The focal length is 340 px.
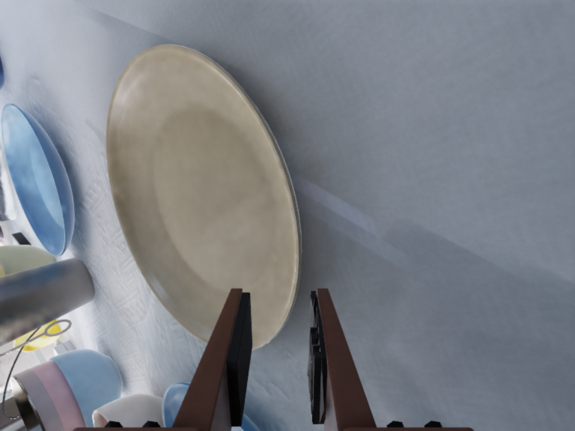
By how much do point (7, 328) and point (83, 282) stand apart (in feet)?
0.289

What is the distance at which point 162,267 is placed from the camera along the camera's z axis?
28.2 centimetres

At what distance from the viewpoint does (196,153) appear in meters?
0.224

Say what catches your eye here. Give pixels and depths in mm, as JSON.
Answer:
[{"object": "multicolored bowl", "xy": [46, 399], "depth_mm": 411}, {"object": "beige plate", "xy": [165, 153], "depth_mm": 248}, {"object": "grey thermos cup", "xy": [40, 284], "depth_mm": 414}, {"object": "blue plate", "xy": [36, 185], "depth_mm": 491}]

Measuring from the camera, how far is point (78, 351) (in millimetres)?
480

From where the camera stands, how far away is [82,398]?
43.1cm

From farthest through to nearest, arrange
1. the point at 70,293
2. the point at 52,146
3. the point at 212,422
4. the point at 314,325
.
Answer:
the point at 70,293 → the point at 52,146 → the point at 314,325 → the point at 212,422

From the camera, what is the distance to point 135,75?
0.710 ft

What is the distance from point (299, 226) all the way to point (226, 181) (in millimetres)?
75

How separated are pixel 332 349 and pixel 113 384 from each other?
1.611 ft

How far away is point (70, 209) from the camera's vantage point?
39.4 cm

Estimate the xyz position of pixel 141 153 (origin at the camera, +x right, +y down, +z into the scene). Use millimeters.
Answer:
(-113, -48, 262)

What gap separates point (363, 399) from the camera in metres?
0.082

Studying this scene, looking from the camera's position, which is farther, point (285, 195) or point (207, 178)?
point (207, 178)

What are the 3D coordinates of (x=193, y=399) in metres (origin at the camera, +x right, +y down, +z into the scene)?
(-0.023, 0.044, 0.082)

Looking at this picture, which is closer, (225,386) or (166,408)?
(225,386)

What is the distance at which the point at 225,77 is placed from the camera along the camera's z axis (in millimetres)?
159

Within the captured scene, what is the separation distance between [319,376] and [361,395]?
0.057 ft
